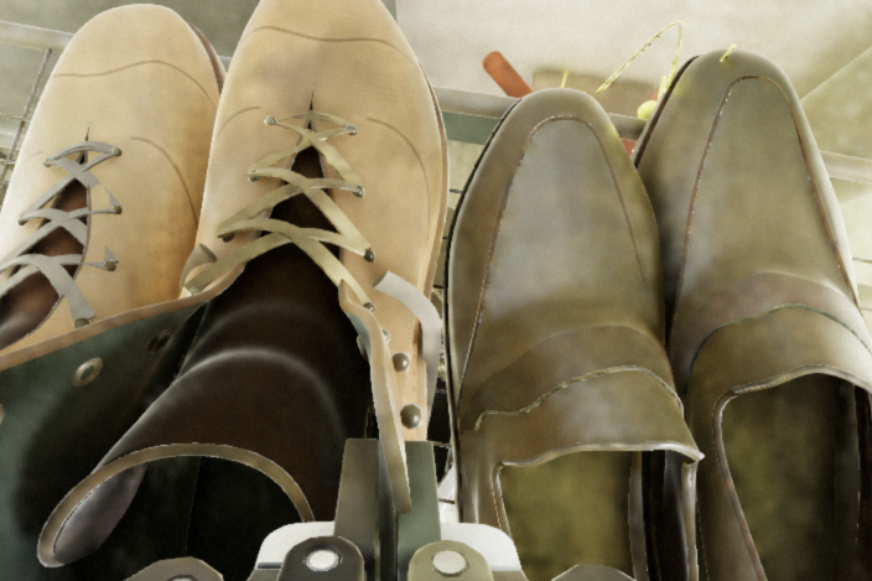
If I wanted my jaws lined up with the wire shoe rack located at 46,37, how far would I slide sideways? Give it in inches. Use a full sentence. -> The left/right gap between the gripper fingers and the wire shoe rack located at 46,37 measures 8.4 inches left.
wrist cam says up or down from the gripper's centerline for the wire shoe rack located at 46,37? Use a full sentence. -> From the wrist cam's viewpoint, getting the tool on the wire shoe rack located at 46,37 means going up.
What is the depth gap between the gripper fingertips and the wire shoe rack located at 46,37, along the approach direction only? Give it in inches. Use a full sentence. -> In the gripper's forward direction, the gap from the tips to the wire shoe rack located at 46,37 measures 10.7 inches.
